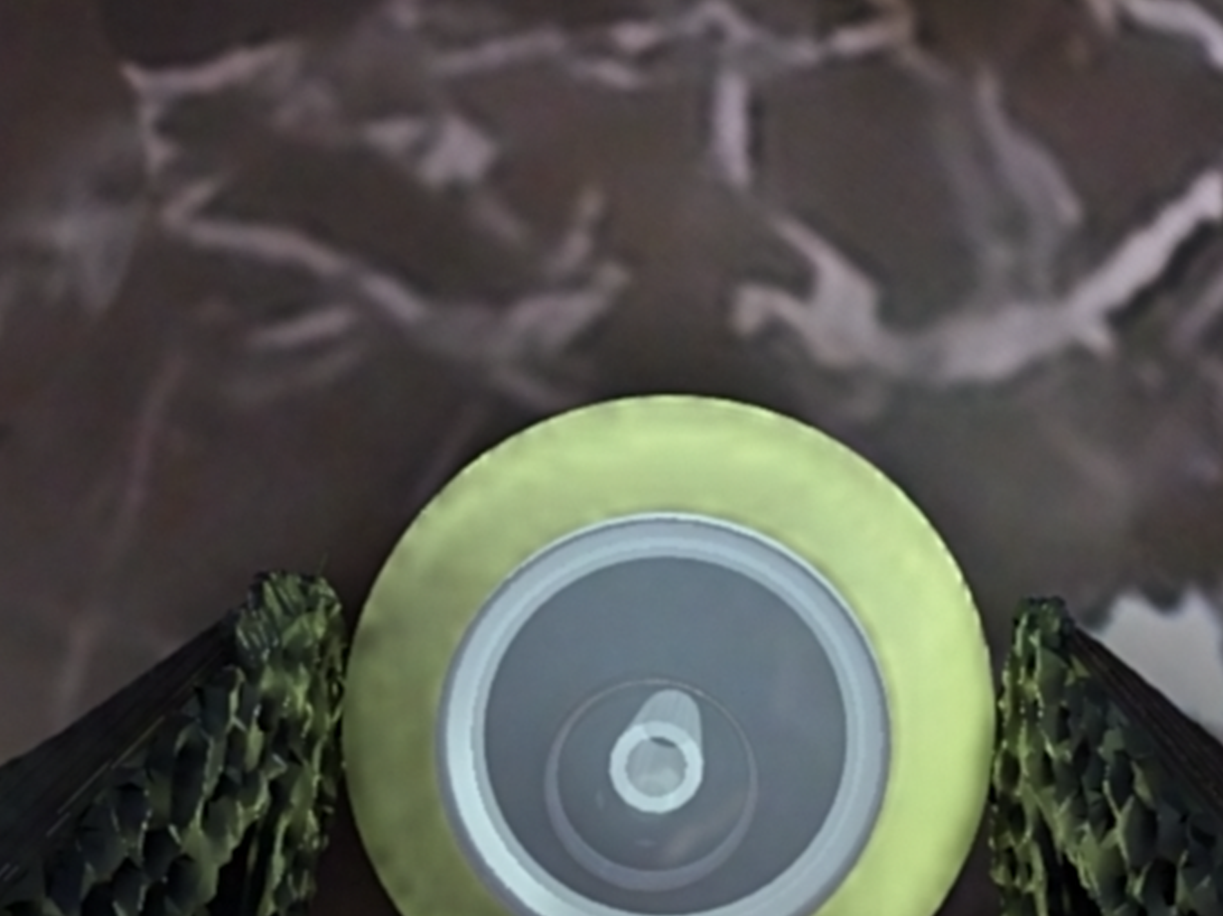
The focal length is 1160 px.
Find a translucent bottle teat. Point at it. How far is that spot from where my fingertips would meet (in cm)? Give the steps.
Where the fingertips would meet: pixel (669, 647), depth ~ 10.1 cm
Translucent bottle teat: pixel (715, 814), depth ~ 5.9 cm
Forward = object depth - fingertip depth = 5.9 - 10.1 = -4.2 cm
Right of the fingertips ~ 0.1 cm
Down from the fingertips ~ 0.3 cm
Total distance = sqrt(forward**2 + right**2 + down**2) = sqrt((-4.2)**2 + 0.1**2 + 0.3**2) = 4.2 cm
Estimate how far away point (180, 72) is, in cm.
12.8
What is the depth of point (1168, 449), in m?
0.121
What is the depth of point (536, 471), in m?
0.098
